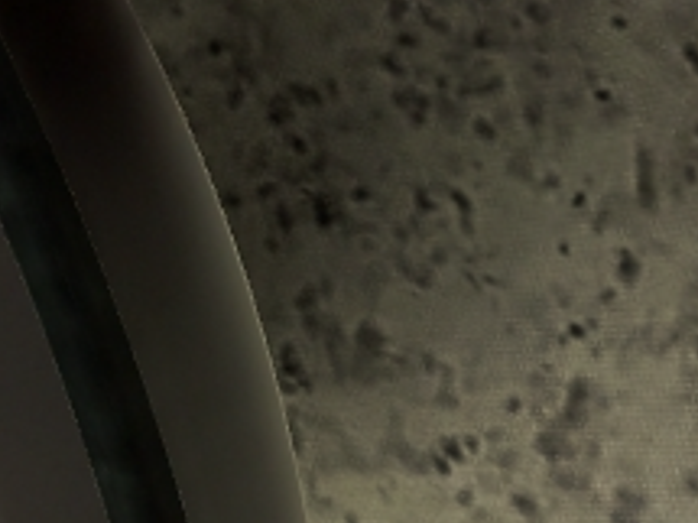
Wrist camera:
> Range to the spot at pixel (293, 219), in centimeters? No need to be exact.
It's roughly 28 cm from the lens.
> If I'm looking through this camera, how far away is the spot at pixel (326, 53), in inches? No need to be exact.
That's 10 in.
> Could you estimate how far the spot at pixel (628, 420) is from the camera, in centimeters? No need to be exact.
26 cm or so.
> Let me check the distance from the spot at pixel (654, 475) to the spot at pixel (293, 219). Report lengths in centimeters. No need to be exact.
6 cm
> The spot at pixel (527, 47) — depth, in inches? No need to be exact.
It's roughly 10 in from the lens.
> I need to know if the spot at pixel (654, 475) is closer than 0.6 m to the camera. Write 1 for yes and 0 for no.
1
